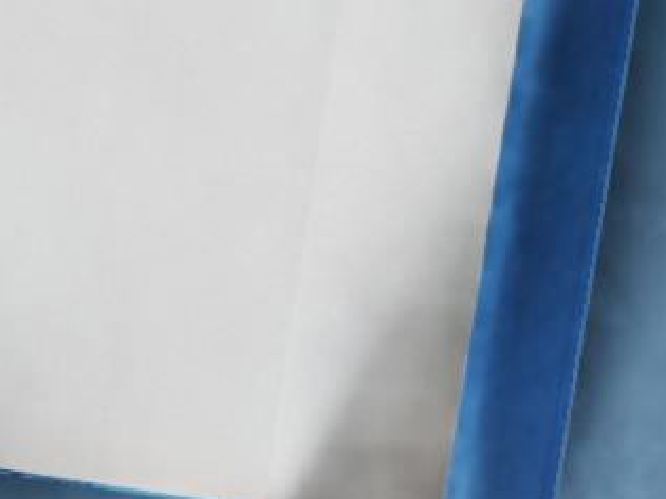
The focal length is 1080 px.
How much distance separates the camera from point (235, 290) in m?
0.209

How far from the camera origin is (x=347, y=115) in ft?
0.670

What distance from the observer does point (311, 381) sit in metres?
0.208

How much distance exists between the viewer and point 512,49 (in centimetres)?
20.0

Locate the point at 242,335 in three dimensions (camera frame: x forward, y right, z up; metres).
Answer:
(0.209, -0.017, -0.016)

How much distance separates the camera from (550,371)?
170mm

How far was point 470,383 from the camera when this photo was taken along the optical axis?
0.560 feet

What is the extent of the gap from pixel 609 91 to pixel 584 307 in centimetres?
3.5

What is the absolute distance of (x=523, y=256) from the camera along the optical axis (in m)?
0.169

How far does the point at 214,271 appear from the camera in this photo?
209 millimetres

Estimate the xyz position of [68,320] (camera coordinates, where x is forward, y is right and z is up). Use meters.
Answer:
(0.213, -0.049, -0.013)

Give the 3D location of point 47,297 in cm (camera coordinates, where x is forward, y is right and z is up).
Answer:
(21.3, -5.3, -0.9)

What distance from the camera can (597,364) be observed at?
8.04 inches
